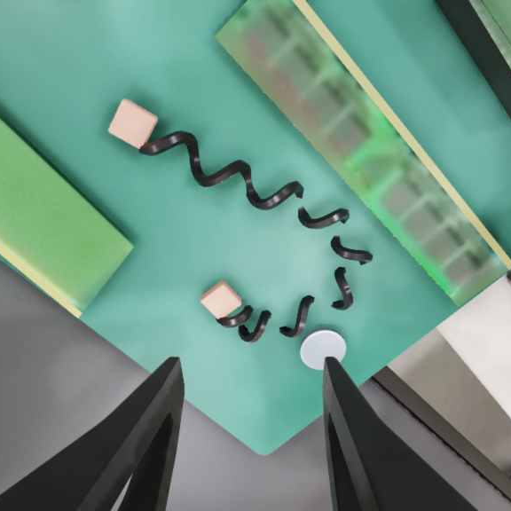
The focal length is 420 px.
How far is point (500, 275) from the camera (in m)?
0.175
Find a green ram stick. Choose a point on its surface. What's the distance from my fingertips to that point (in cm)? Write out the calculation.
Where the fingertips would meet: at (253, 371), depth: about 12.4 cm
Green ram stick: at (414, 194), depth: about 15.9 cm
Ahead = object depth - fingertip depth = 15.9 - 12.4 = 3.5 cm
Right of the fingertips: about 5.8 cm
Down from the fingertips: about -5.7 cm
Distance = sqrt(ahead^2 + right^2 + down^2) = sqrt(3.5^2 + 5.8^2 + (-5.7)^2) = 8.9 cm
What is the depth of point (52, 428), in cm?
19.8
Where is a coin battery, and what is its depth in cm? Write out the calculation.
Pixel: (324, 342)
Opposite edges: (300, 358), (343, 338)
Size in pixels = sqrt((343 - 300)^2 + (358 - 338)^2) = 47 px
True size: about 2.0 cm
Depth = focal length * true size / size in pixels = 420 * 2.0 / 47 = 17.9 cm
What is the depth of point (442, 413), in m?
1.198
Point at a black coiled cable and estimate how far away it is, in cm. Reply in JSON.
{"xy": [137, 128], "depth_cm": 13.8}
